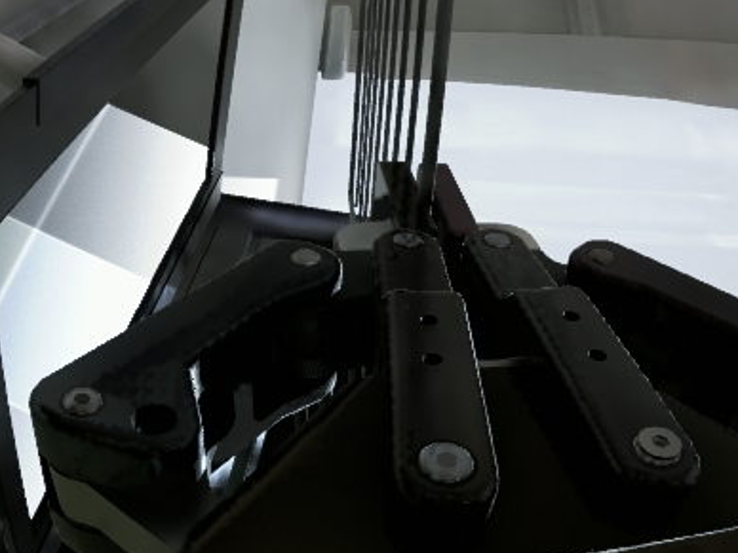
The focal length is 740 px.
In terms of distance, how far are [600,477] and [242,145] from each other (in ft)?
1.82

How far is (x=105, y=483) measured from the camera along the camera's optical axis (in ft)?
0.28

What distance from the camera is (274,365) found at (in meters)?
0.13

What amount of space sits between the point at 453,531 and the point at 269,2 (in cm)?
67.9

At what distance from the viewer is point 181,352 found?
98 mm

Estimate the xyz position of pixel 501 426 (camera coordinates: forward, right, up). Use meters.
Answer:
(0.092, 0.017, -0.019)

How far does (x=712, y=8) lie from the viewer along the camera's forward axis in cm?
116.3

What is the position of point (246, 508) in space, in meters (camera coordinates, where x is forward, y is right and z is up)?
(0.079, -0.013, -0.026)

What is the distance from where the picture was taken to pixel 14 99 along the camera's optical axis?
14.0 centimetres

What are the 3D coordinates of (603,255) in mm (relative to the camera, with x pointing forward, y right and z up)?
(128, 42, 3)

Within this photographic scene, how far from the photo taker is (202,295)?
109mm

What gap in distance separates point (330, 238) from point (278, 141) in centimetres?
36.8

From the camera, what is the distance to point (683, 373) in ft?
0.39

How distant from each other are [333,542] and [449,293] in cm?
4.5

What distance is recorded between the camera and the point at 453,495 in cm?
7.4

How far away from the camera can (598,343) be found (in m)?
0.10
